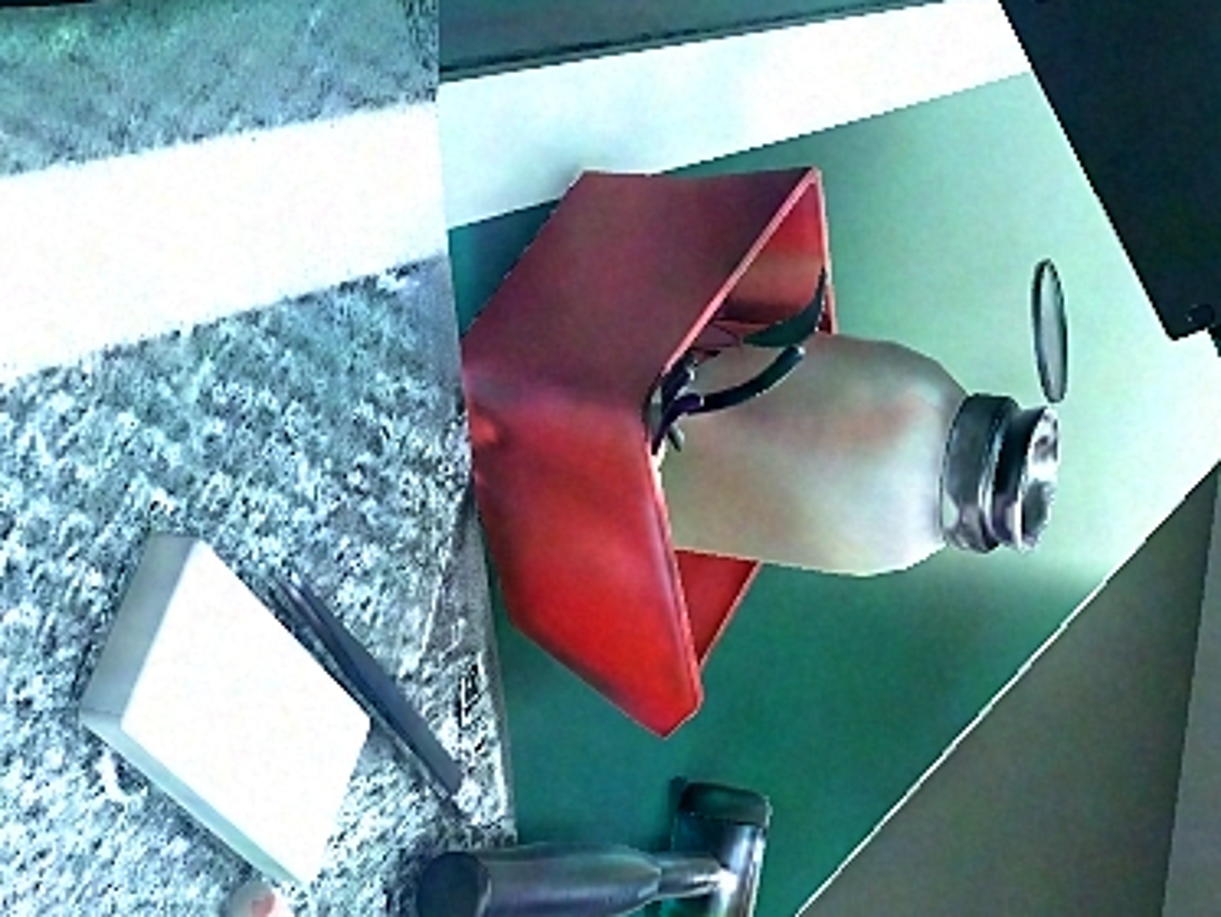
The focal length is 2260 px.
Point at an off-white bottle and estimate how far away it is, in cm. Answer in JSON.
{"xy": [983, 486], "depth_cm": 58.9}
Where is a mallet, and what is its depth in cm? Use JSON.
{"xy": [679, 879], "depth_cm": 73.0}
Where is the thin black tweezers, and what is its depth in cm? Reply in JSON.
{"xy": [407, 728], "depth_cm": 57.1}
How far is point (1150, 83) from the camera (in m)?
0.442
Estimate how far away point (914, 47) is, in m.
0.869
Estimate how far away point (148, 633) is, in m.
0.451
